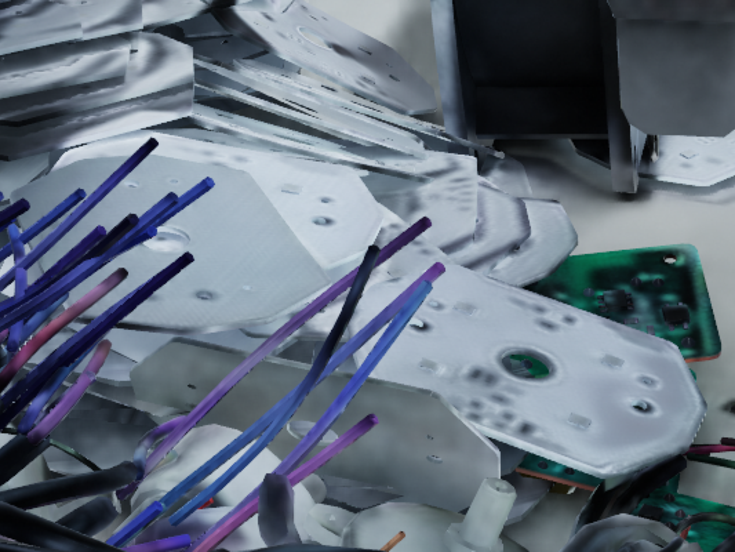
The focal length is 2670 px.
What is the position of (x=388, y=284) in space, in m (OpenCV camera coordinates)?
(0.004, 0.002, 0.459)

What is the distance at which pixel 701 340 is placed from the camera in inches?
18.99

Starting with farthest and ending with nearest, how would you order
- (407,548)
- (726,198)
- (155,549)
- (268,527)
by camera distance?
(726,198) → (407,548) → (155,549) → (268,527)

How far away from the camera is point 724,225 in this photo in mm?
558

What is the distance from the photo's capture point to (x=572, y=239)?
0.50 m

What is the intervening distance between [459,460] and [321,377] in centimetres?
7.0

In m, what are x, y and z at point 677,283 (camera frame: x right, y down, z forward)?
(0.057, 0.001, 0.494)

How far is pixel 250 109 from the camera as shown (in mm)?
606

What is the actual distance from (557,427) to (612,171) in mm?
142

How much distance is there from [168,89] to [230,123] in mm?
29

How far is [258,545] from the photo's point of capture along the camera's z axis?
1.303 ft

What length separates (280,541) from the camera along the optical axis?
0.31m

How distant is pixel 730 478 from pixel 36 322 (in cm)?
14.7

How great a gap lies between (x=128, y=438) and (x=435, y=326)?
0.06 m

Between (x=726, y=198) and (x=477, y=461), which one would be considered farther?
(x=726, y=198)

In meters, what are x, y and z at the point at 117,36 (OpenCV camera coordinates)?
(-0.049, -0.047, 0.521)

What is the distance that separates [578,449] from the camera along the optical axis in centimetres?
42.8

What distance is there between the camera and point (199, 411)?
14.59 inches

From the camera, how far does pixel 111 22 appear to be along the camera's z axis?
51.4 cm

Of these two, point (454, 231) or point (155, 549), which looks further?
point (454, 231)

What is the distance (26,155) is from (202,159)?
1.26 inches

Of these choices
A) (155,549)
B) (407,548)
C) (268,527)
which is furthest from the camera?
(407,548)

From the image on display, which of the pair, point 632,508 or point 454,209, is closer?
point 632,508
